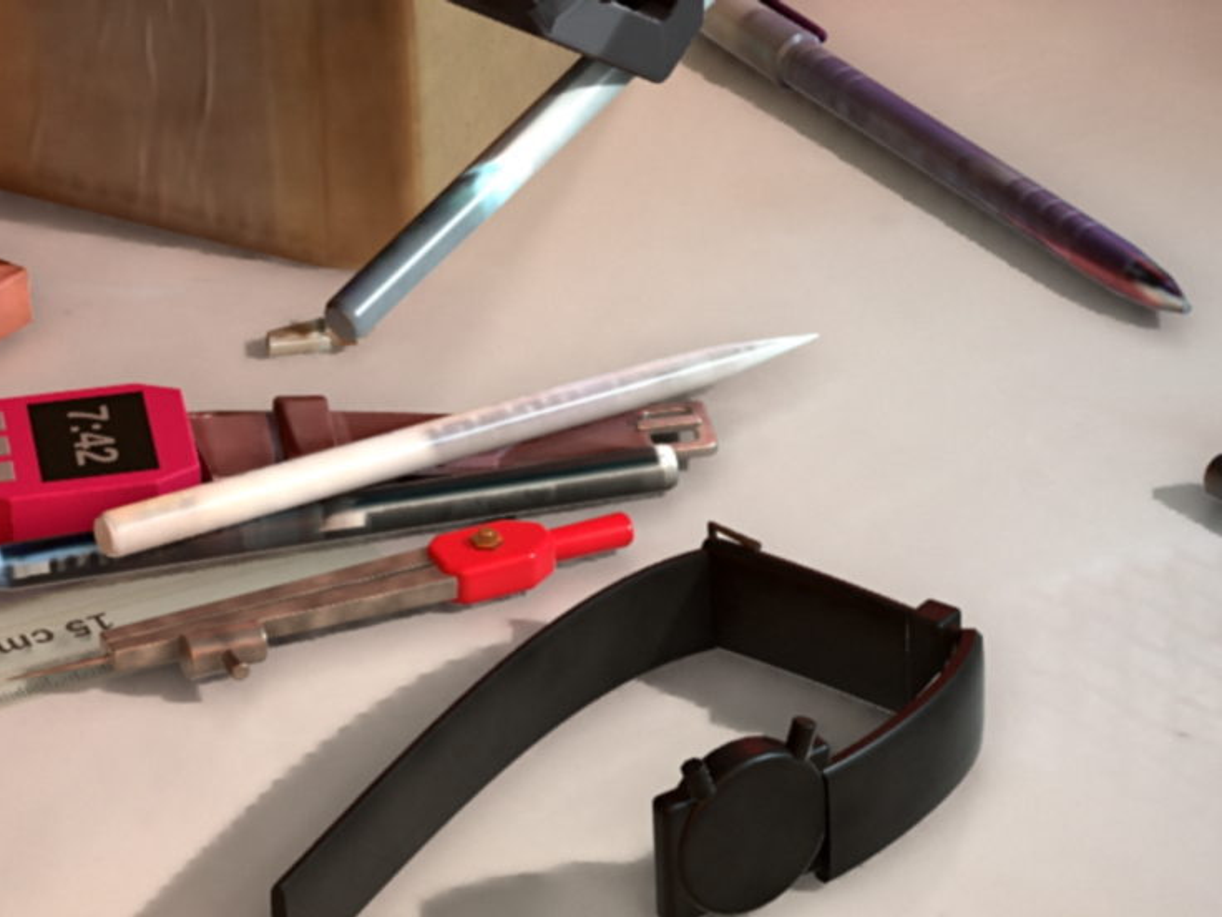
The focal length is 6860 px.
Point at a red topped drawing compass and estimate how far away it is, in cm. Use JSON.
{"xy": [200, 647], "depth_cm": 116.9}
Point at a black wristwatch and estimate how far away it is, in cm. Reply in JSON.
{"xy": [935, 671], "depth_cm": 114.2}
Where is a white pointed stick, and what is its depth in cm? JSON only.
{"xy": [454, 441], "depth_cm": 121.5}
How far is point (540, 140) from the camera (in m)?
1.157
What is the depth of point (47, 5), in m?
1.307
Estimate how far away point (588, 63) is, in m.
1.166
